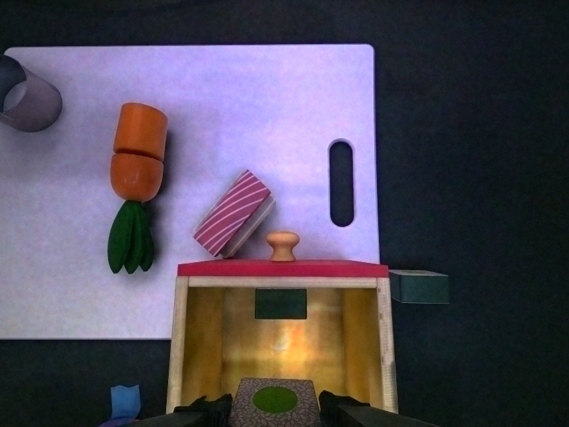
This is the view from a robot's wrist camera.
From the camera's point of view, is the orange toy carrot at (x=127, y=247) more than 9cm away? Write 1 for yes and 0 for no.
1

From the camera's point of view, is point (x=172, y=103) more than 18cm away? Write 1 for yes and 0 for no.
1

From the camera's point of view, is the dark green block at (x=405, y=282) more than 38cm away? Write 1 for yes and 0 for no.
0

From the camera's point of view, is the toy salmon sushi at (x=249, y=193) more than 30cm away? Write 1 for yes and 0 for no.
0

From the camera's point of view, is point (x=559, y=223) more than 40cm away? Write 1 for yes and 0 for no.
0

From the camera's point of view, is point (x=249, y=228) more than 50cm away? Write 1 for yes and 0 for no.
0

